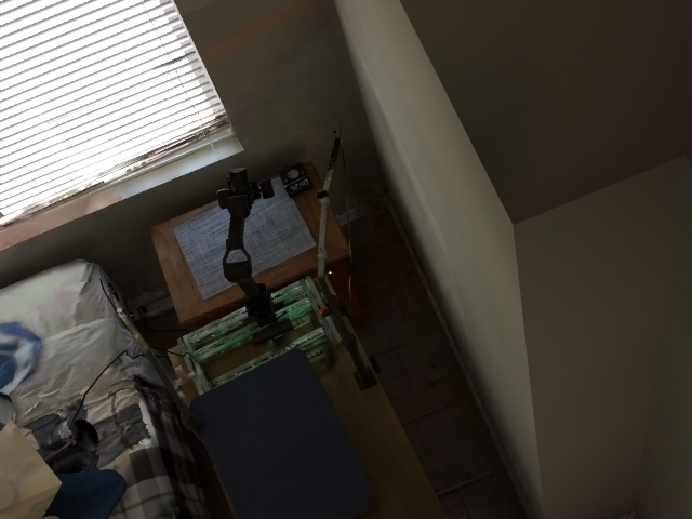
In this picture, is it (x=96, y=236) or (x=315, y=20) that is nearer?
(x=315, y=20)

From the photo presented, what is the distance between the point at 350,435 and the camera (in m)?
3.843

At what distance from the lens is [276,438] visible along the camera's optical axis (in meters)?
3.597

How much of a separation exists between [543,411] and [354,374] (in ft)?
3.332

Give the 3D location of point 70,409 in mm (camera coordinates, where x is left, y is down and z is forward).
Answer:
(938, 510, 4123)

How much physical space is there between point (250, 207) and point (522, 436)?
111.4cm

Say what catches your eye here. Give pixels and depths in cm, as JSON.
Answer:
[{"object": "black alarm clock", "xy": [298, 183], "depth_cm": 436.2}, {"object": "dark rectangular slab", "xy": [271, 434], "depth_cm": 360.5}]

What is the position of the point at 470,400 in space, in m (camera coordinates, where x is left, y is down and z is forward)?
(-0.476, 0.538, 4.608)

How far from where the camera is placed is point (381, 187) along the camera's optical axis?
194.13 inches

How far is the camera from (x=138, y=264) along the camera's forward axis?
478.4 centimetres

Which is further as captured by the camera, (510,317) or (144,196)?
(144,196)

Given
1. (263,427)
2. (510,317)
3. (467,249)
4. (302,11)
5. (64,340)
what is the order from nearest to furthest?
(510,317) < (467,249) < (263,427) < (302,11) < (64,340)

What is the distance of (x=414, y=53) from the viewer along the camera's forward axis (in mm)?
2503

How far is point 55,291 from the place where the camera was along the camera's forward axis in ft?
14.317

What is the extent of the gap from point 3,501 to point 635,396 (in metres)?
1.866

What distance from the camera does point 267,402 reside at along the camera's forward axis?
3.654 metres

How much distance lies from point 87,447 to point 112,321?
1.604 ft

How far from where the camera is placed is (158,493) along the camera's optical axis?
3943mm
